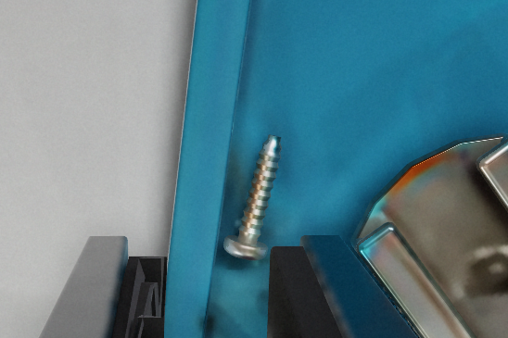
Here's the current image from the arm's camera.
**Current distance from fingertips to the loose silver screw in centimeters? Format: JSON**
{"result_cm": 1.6}

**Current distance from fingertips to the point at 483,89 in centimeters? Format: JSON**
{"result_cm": 4.0}

